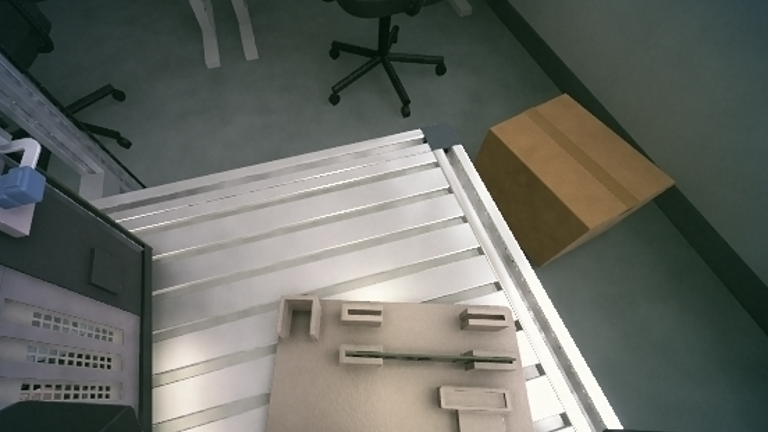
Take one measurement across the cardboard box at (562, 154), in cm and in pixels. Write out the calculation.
Actual size ≈ 49.4 cm
Edge pixels: (535, 107), (606, 231)
Apparent size = √((606 − 535)² + (231 − 107)²) = 143 px
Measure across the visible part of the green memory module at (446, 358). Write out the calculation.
Actual size ≈ 13.3 cm
Edge pixels: (346, 354), (510, 361)
Apparent size = √((510 − 346)² + (361 − 354)²) = 164 px
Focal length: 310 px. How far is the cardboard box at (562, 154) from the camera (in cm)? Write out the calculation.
Distance from the camera = focal length × actual size / apparent size = 310 × 49.4 / 143 = 107.1 cm
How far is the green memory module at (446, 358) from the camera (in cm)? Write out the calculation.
Distance from the camera = focal length × actual size / apparent size = 310 × 13.3 / 164 = 25.1 cm
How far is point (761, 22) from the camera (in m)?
0.88
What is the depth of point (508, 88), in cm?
158.0
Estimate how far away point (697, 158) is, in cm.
109.9
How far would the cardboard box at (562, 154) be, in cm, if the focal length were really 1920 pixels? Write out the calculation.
Distance from the camera = focal length × actual size / apparent size = 1920 × 49.4 / 143 = 663.3 cm
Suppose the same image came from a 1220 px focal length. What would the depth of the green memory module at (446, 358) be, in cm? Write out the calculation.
Distance from the camera = focal length × actual size / apparent size = 1220 × 13.3 / 164 = 98.9 cm
